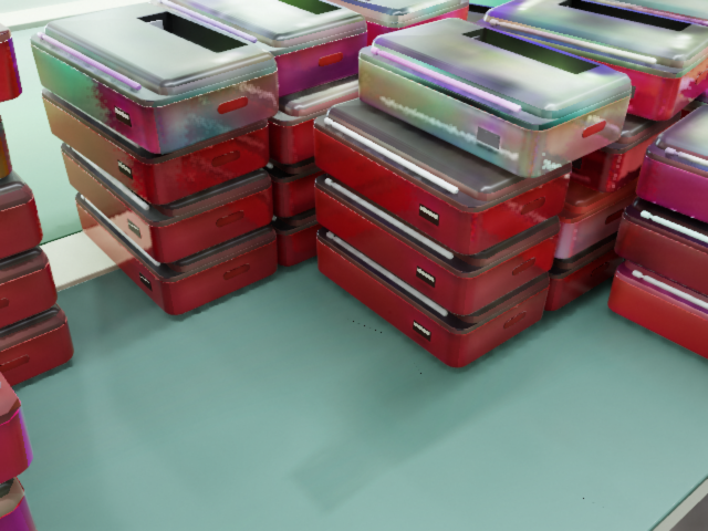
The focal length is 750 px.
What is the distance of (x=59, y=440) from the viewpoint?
0.324m

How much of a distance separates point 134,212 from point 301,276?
0.103 meters

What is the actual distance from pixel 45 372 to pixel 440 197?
204 mm

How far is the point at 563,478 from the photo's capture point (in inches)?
12.37

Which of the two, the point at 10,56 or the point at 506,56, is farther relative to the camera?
the point at 506,56

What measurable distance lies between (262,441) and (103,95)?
167 millimetres

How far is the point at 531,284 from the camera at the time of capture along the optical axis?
374mm

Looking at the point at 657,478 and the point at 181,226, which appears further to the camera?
the point at 181,226

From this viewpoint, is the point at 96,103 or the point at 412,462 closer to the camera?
the point at 412,462

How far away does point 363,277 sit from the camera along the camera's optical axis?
0.392m

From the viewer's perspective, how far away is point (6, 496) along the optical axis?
22.3 centimetres

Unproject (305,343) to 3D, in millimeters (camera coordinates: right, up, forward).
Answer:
(-24, -39, 381)

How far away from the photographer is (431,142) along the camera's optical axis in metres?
0.347

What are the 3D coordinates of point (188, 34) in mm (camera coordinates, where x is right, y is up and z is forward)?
(-85, 119, 389)

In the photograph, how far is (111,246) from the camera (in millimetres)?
420

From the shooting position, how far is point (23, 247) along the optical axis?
12.47 inches

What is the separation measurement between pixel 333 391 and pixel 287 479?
0.055 meters

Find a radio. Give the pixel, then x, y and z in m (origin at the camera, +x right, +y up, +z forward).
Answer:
(443, 66), at (0.040, 0.089, 0.337)
